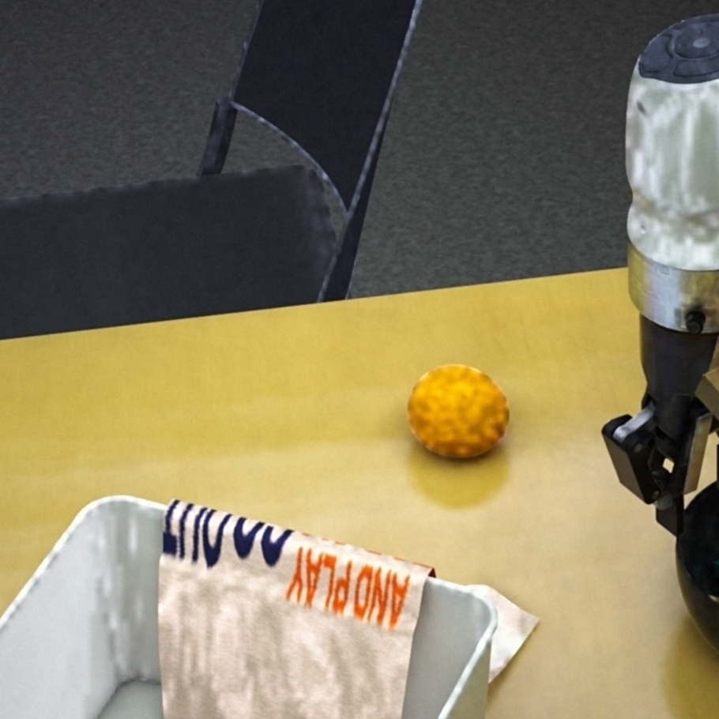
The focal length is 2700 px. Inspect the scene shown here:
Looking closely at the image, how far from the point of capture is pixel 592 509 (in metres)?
1.977

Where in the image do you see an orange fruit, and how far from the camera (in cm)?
(455, 396), 199.4 cm

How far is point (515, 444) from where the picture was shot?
2.037 metres

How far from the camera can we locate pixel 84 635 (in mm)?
1779

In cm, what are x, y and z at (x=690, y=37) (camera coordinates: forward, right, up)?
(153.0, 18.8, 18.3)

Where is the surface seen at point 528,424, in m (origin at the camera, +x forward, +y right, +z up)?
(2.054, 0.129, -0.050)

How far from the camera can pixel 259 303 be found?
263.4cm

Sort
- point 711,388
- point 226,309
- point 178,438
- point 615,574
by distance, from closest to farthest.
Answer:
1. point 711,388
2. point 615,574
3. point 178,438
4. point 226,309

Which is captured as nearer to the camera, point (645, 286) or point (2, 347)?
point (645, 286)

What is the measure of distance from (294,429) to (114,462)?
0.140 metres

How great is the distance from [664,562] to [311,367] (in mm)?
346

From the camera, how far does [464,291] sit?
2187mm

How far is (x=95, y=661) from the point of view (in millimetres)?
1802

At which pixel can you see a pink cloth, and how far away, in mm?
[300,623], 1724 mm

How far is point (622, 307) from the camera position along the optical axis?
2.165m

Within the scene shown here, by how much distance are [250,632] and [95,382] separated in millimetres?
421

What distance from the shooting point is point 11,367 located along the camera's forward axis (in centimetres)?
212.6

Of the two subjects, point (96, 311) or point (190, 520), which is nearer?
point (190, 520)

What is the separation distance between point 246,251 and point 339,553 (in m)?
1.027
